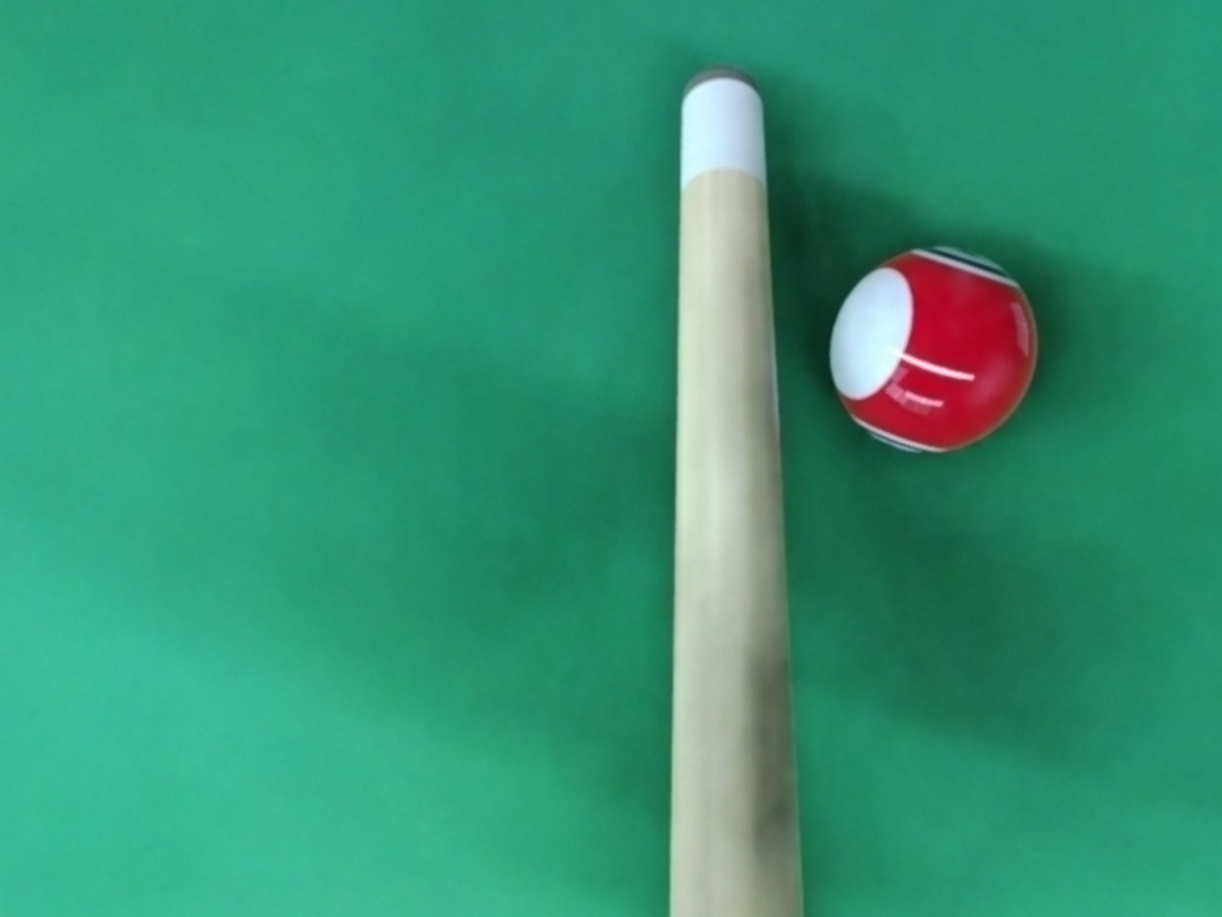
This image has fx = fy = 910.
* **gripper opening for the red pool ball seen at (942, 335):** 1 inch
